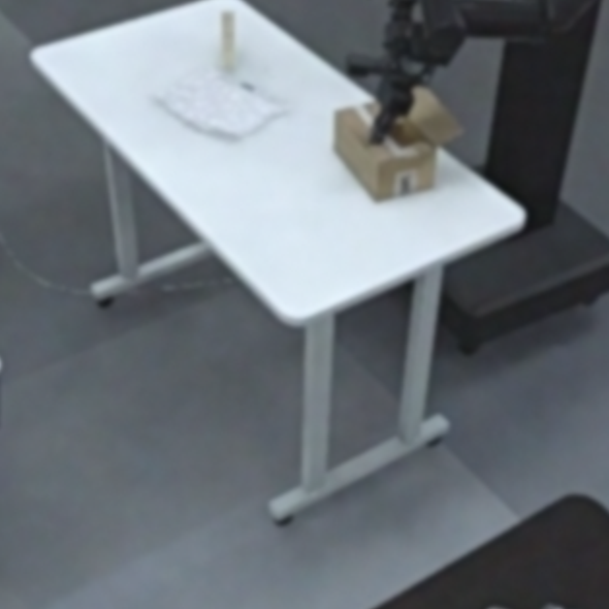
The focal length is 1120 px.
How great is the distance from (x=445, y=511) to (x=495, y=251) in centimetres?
78.0

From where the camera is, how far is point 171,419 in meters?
2.949

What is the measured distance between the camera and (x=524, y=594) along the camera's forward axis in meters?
1.716

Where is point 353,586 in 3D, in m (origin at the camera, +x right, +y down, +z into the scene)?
(0.114, 0.652, 2.580)

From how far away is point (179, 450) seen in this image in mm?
2869

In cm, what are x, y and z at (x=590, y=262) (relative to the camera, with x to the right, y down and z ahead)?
(78.8, -11.5, 310.4)

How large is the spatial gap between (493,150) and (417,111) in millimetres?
724

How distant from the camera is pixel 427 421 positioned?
2.846m

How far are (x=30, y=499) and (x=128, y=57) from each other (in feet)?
3.666

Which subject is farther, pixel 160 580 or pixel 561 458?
pixel 561 458

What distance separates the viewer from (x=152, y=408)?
297.8 cm

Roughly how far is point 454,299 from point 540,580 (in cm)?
132.7

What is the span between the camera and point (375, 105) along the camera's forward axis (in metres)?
2.453

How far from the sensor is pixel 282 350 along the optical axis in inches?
124.51

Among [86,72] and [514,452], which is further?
[514,452]

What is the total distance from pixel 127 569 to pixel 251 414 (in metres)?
0.570

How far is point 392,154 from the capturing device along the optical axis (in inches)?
90.46

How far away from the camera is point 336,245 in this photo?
224.1 cm

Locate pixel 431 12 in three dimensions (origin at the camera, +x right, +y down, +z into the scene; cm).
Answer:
(23.6, -54.1, 209.6)

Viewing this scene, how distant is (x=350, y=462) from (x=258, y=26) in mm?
1144
